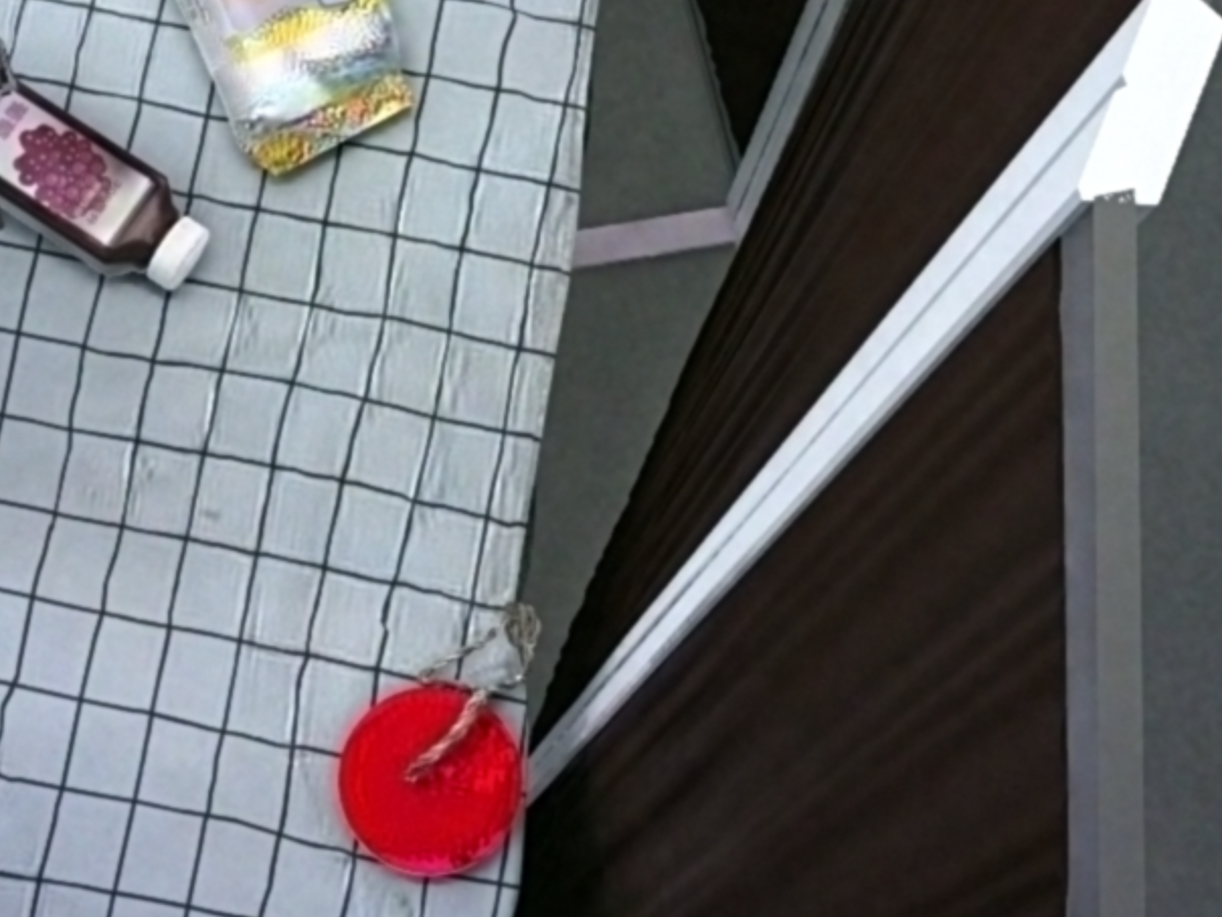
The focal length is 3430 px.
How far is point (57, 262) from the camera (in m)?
1.806
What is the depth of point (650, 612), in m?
1.628
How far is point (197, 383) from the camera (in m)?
1.790
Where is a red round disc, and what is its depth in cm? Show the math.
Position in the image: (405, 760)
Endpoints: (356, 726), (515, 743)
Apparent span = √((515 − 356)² + (743 − 726)²) = 160 px
True span ≈ 8.1 cm
Distance from the camera = focal length × true span ÷ apparent span = 3430 × 8.1 ÷ 160 = 173.6 cm
